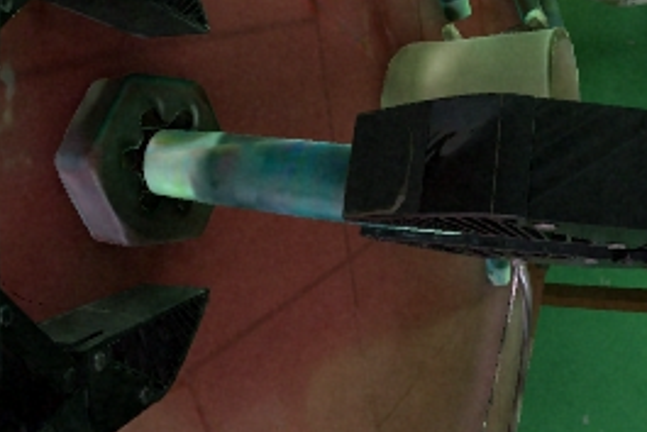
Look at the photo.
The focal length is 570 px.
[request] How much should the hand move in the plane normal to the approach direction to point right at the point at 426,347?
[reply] The alignment correction needed for the point at 426,347 in gripper coordinates is 71 mm to the right and 133 mm down.
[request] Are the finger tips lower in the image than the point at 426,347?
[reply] No.
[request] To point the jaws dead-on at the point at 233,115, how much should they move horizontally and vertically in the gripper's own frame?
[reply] 0 mm to the right and 19 mm up should do it.
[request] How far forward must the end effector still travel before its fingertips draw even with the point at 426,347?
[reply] 214 mm more.
